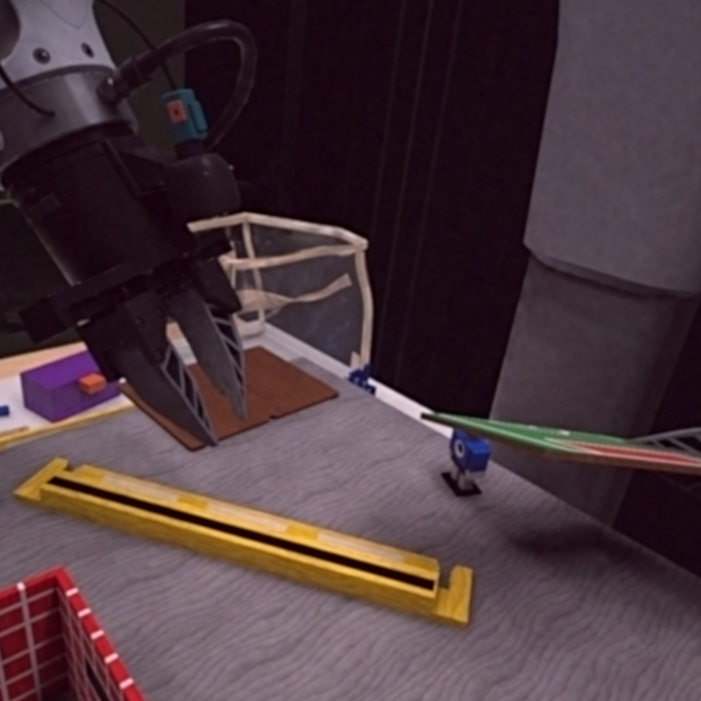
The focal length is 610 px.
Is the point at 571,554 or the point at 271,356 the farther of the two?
the point at 271,356

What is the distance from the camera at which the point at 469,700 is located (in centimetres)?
28.3

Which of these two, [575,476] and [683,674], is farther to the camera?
[575,476]

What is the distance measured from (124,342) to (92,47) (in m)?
0.137

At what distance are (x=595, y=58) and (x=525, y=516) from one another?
321 millimetres

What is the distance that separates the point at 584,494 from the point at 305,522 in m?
0.279

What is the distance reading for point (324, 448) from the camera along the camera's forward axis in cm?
45.9

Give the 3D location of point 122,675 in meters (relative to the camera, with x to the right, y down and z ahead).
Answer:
(-0.077, 0.109, 0.201)

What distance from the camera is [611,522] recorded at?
61.1 centimetres

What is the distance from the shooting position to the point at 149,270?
0.957ft

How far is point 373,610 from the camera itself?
324 mm

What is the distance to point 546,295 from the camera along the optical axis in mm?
518

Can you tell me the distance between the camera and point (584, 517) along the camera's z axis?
0.420 metres

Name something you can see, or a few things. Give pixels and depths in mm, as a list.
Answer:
- side board (274, 547): 336 mm
- blue keeper (466, 449): 412 mm

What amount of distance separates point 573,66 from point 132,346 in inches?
14.50

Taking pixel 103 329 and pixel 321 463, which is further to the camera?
pixel 321 463

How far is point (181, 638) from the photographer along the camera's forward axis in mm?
294

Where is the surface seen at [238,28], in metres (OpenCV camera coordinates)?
(-0.051, -0.145, 0.279)
